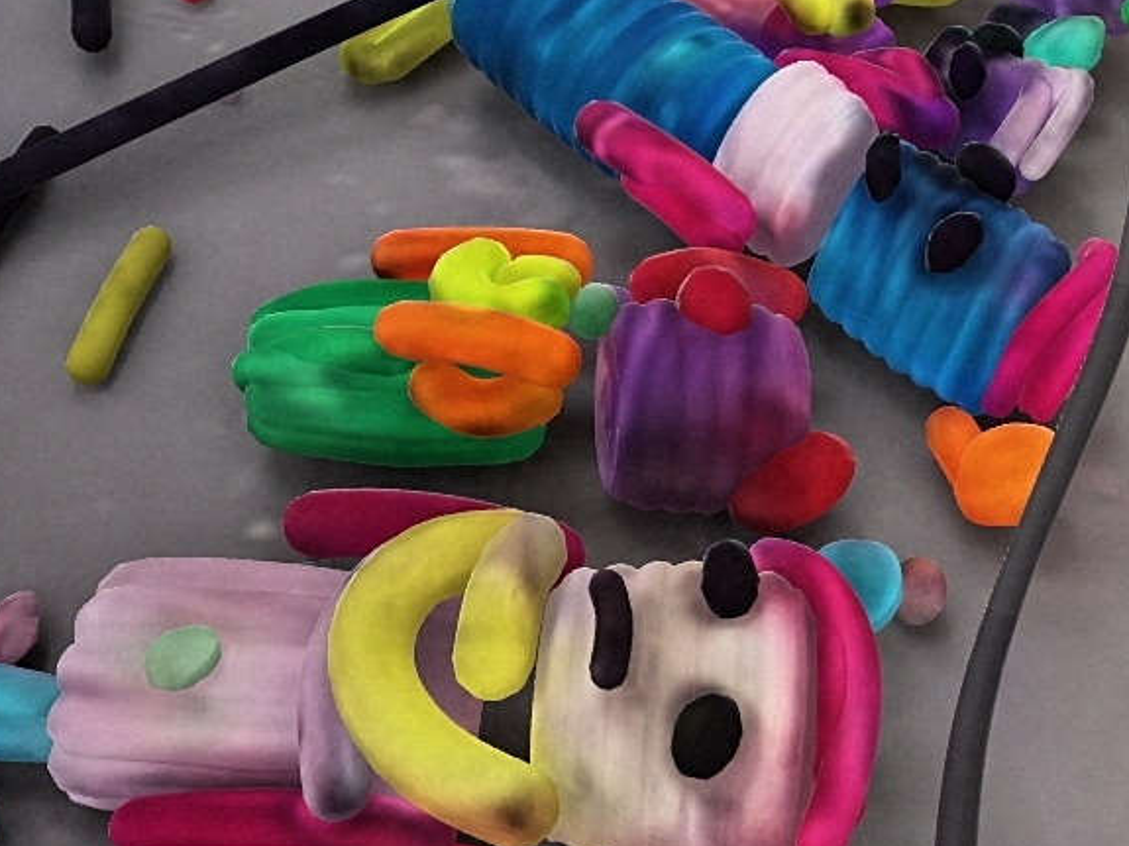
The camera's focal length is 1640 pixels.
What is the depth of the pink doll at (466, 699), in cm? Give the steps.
Real size ≈ 8.9 cm
Endpoints: (57, 668), (879, 732)
Size in pixels = √((879 − 57)² + (732 − 668)²) = 824 px
Distance from the camera = focal length × real size ÷ size in pixels = 1640 × 8.9 ÷ 824 = 17.7 cm
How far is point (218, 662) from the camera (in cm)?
17.8
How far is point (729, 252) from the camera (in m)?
0.24
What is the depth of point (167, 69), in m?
0.28
